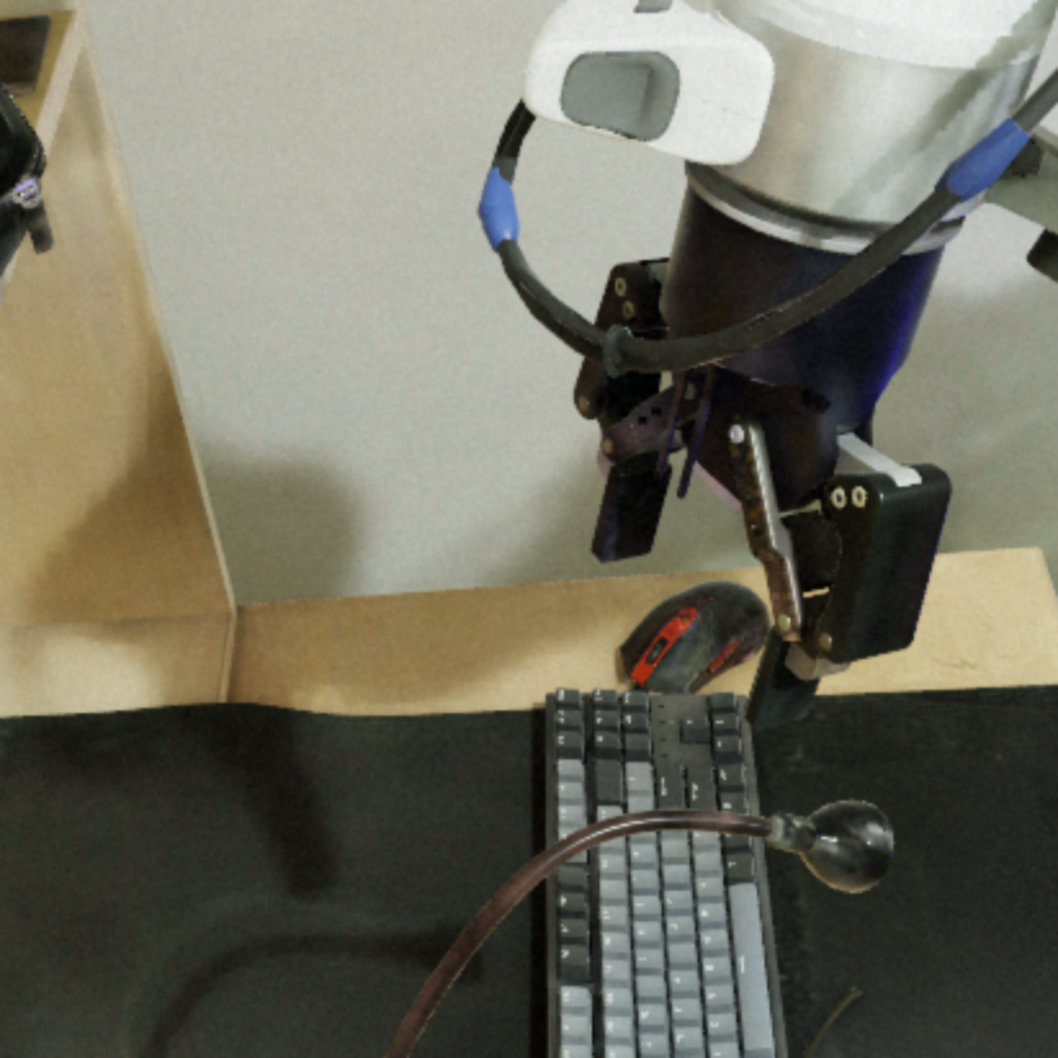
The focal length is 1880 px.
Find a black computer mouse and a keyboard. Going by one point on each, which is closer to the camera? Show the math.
Black computer mouse: at (732, 624), depth: about 127.1 cm
Keyboard: at (691, 1018), depth: about 105.0 cm
Compare the depths: 105.0 < 127.1
Closer to the camera: keyboard
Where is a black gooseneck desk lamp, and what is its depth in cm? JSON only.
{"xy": [855, 830], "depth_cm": 65.6}
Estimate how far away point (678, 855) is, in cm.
113.3
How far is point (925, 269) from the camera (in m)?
0.52
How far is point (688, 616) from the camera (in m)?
1.27
